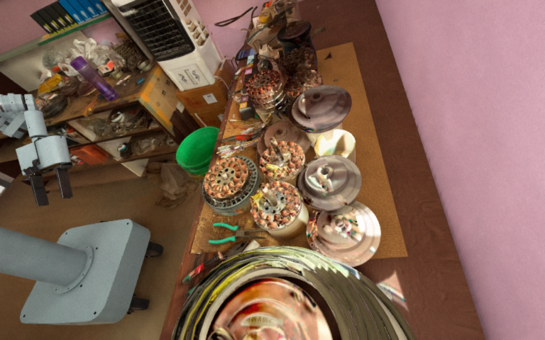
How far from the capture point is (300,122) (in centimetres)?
62.8

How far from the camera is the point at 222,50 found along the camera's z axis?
1.65 meters

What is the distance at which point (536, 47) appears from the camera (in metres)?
0.24

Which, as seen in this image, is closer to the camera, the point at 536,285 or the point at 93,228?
the point at 536,285

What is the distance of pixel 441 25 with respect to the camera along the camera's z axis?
454 millimetres

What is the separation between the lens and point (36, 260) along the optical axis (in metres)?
1.09

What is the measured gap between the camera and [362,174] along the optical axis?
0.64 m

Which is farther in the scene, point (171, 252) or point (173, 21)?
point (171, 252)

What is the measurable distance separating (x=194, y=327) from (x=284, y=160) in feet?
1.31

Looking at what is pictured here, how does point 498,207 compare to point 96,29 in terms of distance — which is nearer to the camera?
point 498,207

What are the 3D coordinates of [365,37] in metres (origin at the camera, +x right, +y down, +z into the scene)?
(0.372, -0.531, 0.978)

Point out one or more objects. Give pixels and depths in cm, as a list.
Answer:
- brown cardboard boxes [207,102]: 163.7 cm
- copper wound stator core [223,178]: 69.6 cm
- white air cooler [199,65]: 141.5 cm
- teal handled needle nose pliers [238,233]: 65.2 cm
- motor cover [307,108]: 62.3 cm

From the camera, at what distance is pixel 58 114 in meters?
1.55

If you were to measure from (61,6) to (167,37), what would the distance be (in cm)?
62.2

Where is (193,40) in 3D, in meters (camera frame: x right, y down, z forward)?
(-0.426, -0.697, 1.311)

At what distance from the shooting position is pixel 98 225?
142.4 cm

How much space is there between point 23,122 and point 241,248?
103.9 centimetres

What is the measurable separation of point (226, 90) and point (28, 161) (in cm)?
111.0
